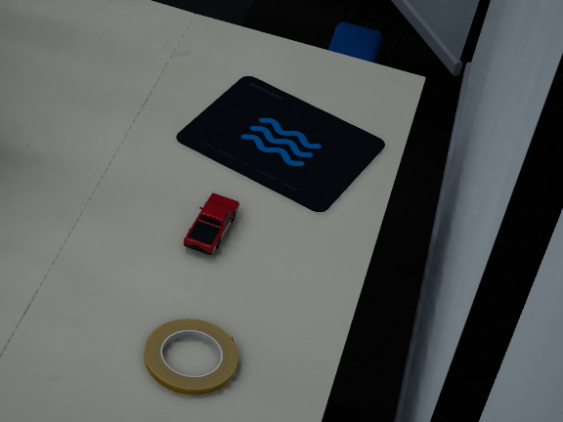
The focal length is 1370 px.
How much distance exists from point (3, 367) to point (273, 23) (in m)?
2.129

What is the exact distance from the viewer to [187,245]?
183.9 centimetres

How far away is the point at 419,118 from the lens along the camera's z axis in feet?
11.251

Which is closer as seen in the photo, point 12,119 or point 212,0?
point 12,119

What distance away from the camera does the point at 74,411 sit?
1615mm

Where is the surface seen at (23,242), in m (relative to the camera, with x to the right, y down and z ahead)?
(-0.341, 0.042, 1.809)

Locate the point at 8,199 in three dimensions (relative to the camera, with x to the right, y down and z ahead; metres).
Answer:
(-0.373, -0.015, 1.865)

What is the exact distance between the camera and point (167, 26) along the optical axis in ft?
7.291

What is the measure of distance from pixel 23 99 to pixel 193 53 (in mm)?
297

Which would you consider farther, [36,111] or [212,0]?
[212,0]

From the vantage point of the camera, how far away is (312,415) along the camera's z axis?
1667mm

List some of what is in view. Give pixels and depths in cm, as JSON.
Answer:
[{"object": "red toy car", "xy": [203, 234], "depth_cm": 184.1}, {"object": "yellow tape roll", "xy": [170, 334], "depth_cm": 171.4}]

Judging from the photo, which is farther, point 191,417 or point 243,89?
point 243,89

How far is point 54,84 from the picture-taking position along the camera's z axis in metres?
2.066

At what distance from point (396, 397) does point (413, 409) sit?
33.42 inches

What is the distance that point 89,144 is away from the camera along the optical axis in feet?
6.485

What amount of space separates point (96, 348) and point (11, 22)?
0.693 m

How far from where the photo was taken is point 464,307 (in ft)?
5.026
